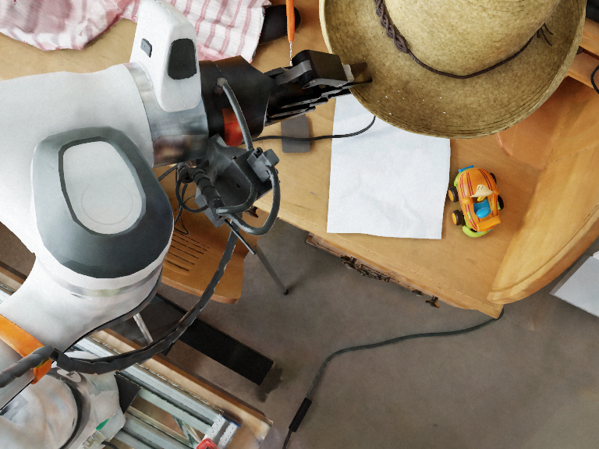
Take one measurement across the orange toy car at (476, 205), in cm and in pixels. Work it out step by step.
Actual size ≈ 12.7 cm
Opposite edges: (464, 168), (485, 233)
Apparent size = √((485 - 464)² + (233 - 168)²) = 68 px
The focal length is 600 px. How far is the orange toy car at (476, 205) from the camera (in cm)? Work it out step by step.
Depth = focal length · actual size / apparent size = 600 · 12.7 / 68 = 112.1 cm
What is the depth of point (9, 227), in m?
0.42
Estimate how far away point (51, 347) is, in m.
0.46
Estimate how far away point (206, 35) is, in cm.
105.4
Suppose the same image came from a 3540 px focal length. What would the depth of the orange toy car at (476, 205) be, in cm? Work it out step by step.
Depth = focal length · actual size / apparent size = 3540 · 12.7 / 68 = 661.1 cm
